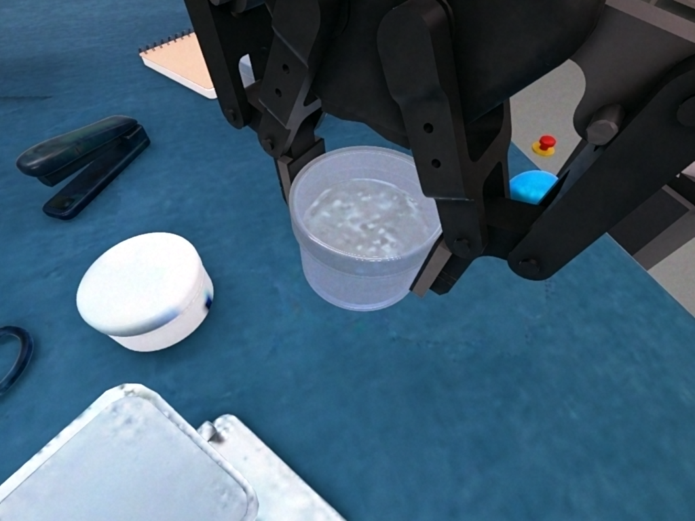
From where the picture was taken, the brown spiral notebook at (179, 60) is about 44.7 cm away.
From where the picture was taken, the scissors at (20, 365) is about 21.8 cm away.
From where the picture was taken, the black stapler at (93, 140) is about 30.3 cm away.
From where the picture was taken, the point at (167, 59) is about 44.7 cm away.
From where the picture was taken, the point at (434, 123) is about 7.5 cm away.
